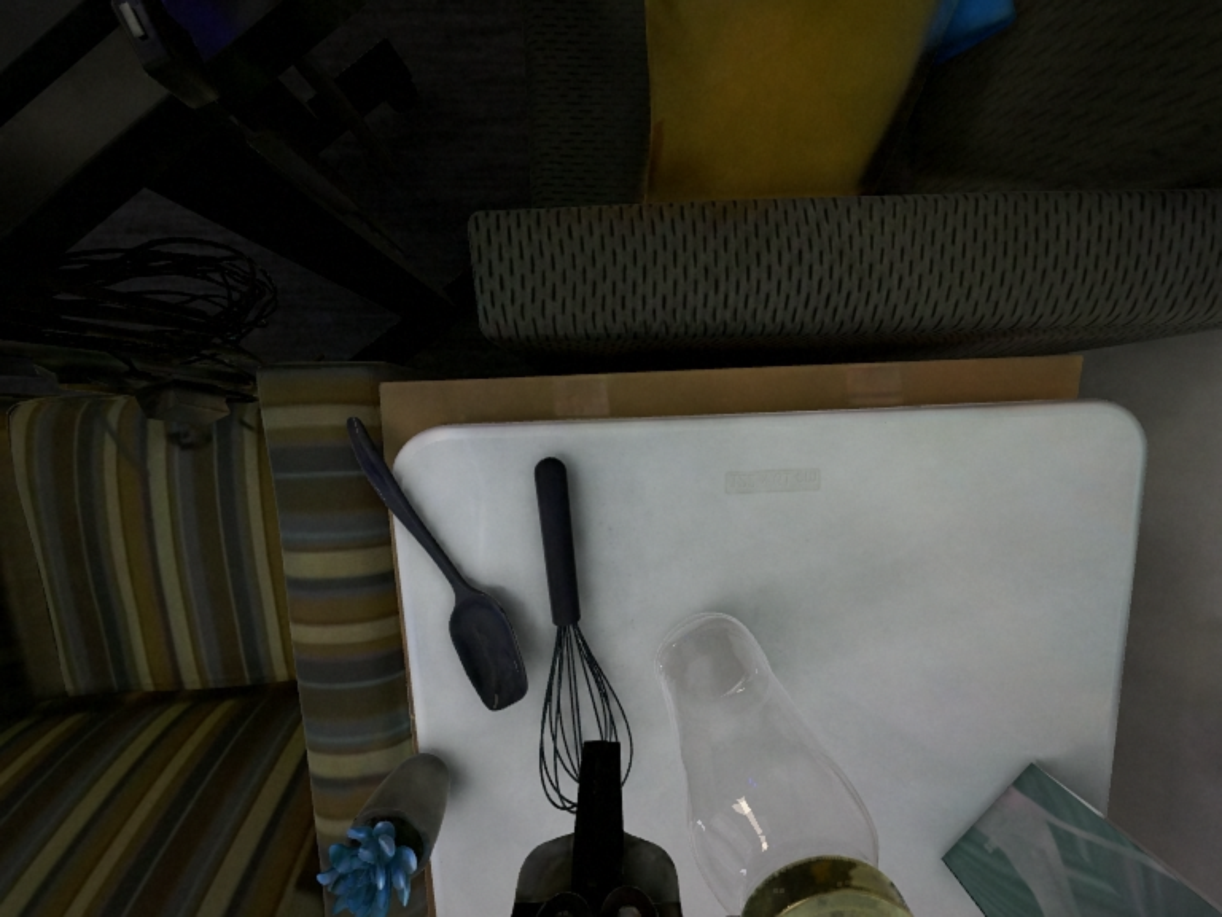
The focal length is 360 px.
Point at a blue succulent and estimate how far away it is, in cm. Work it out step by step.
Position in the image: (360, 871)
Endpoints: (354, 819), (429, 857)
Size in the image = √((429 − 354)² + (857 − 819)²) = 84 px
Physical size ≈ 5.9 cm
Depth = focal length × physical size ÷ size in the image = 360 × 5.9 ÷ 84 = 25.3 cm
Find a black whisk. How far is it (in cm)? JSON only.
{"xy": [562, 570], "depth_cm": 26.1}
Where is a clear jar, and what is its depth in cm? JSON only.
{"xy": [754, 750], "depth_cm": 17.2}
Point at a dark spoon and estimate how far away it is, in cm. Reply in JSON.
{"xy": [492, 634], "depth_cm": 28.9}
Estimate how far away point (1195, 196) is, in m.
0.313
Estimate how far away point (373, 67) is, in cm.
77.2
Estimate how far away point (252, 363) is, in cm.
93.0
